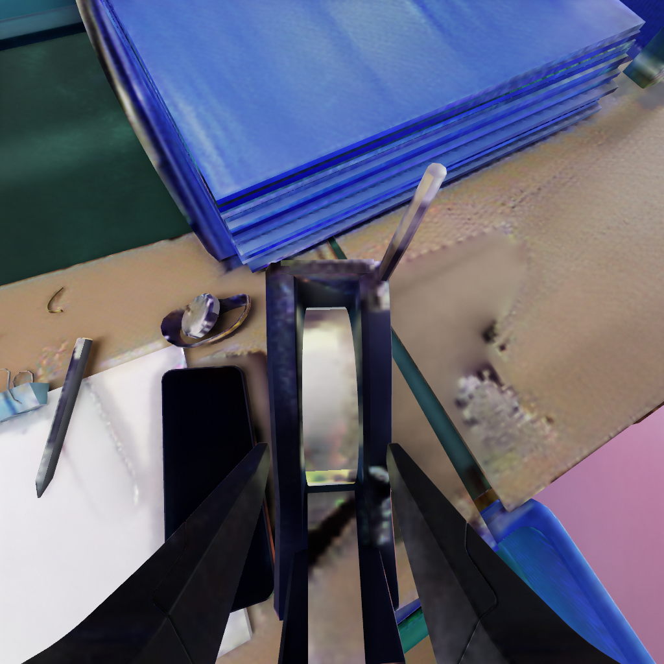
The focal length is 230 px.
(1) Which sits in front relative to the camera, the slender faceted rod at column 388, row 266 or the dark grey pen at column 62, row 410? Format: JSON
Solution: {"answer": "slender faceted rod"}
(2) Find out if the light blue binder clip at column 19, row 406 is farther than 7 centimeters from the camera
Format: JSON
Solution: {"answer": true}
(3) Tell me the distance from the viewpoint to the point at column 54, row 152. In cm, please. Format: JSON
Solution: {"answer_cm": 27.7}
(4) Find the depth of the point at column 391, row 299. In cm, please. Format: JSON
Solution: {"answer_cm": 23.1}
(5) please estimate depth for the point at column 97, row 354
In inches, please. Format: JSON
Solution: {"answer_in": 8.1}
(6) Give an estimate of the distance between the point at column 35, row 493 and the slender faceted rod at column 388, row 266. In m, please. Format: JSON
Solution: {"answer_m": 0.301}
